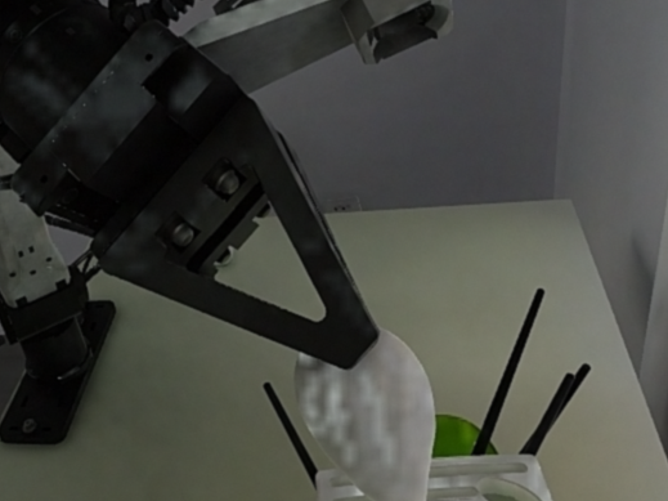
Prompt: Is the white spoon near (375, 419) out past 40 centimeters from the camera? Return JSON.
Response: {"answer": false}

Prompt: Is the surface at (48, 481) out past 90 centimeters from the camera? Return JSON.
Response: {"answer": false}

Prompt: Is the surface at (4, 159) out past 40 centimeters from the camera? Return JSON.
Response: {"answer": true}

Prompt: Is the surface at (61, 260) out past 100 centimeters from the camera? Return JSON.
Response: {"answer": false}

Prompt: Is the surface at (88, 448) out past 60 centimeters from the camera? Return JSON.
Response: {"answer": true}

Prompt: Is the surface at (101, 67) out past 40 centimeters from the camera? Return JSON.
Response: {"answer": false}

